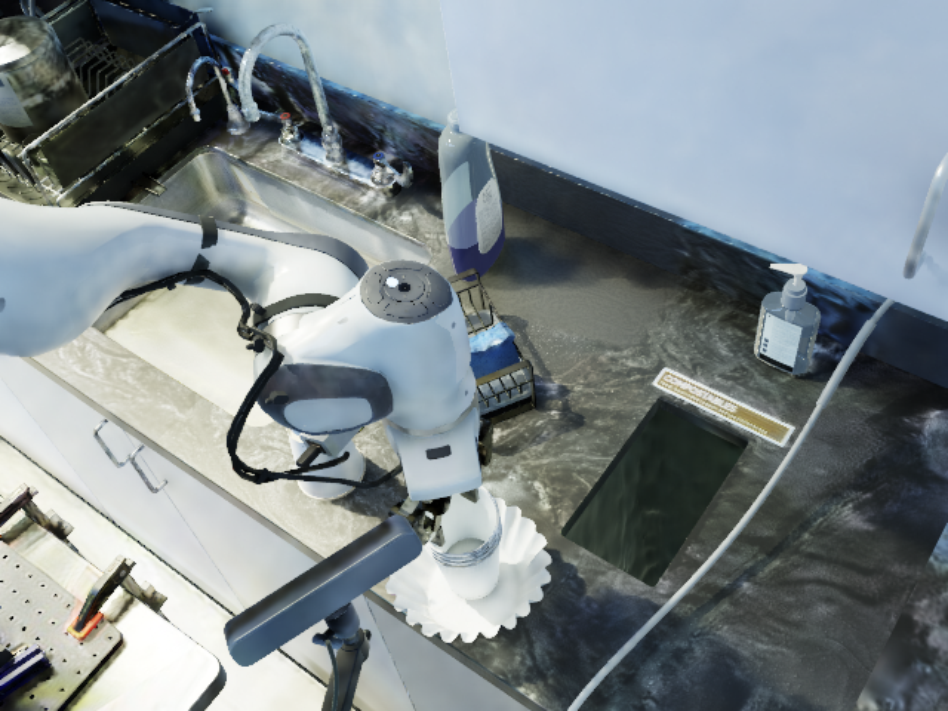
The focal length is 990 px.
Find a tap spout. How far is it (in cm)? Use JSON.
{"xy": [265, 36], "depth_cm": 136.1}
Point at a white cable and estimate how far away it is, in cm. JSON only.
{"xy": [745, 520], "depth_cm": 109.3}
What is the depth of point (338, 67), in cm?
158.4
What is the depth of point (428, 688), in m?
1.366
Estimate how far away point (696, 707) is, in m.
1.018
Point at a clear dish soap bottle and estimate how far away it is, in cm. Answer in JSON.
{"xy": [473, 202], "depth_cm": 132.1}
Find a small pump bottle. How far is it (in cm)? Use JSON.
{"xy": [793, 317], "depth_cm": 119.0}
